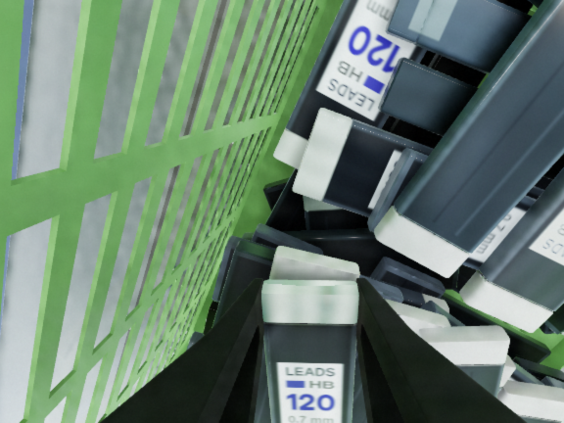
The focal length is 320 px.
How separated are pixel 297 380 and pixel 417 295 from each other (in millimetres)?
63

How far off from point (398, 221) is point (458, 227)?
0.02 meters

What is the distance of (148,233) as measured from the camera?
0.08 metres

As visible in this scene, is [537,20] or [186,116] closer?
[537,20]

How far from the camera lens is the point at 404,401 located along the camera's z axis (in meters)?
0.06

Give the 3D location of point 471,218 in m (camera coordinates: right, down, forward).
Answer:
(0.062, 0.002, 0.100)

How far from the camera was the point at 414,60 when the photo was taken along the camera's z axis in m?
0.10

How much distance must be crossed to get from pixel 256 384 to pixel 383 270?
7.2 cm

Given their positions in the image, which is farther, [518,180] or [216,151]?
[216,151]

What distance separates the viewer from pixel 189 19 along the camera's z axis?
0.488 feet

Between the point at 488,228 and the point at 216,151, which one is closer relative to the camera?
the point at 488,228

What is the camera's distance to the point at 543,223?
9.7 centimetres

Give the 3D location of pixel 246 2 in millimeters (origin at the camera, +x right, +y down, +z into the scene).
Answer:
(-15, -91, 143)

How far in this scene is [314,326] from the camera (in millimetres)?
106

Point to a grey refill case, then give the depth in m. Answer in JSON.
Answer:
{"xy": [413, 158], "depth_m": 0.102}

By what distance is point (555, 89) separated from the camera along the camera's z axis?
0.269 ft

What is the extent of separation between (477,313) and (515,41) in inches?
6.04

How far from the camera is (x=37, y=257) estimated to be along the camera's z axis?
21.6 cm
